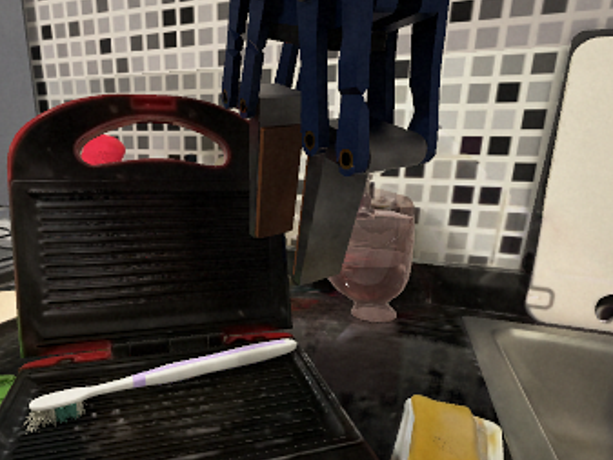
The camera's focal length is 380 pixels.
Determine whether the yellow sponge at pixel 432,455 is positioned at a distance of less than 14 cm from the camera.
Nope
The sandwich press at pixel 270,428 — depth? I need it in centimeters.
22.3
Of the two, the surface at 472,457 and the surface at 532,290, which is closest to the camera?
surface at 472,457
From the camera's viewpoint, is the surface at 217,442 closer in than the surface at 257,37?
Nope
